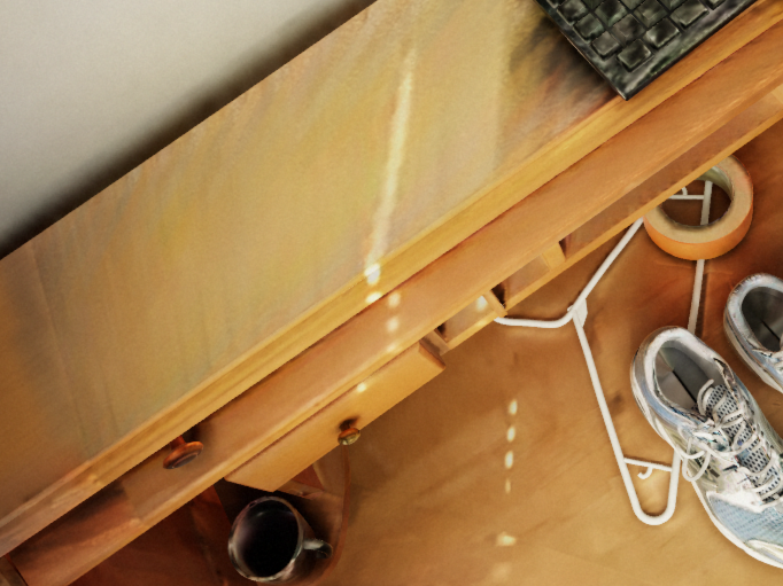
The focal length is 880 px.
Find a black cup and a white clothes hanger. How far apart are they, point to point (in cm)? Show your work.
Black cup: at (264, 546), depth ≈ 94.7 cm
White clothes hanger: at (575, 311), depth ≈ 97.2 cm
Difference in the image plane ≈ 41.9 cm
Depth difference = 97.2 − 94.7 = 2.5 cm
Straight-line distance = √(difference in the image plane² + depth difference²) = √(41.9² + 2.5²) = 42.0 cm
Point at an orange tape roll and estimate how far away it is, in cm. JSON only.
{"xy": [668, 234], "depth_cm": 92.8}
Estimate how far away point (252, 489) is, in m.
0.98
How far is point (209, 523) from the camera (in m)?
0.93
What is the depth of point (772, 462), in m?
0.79
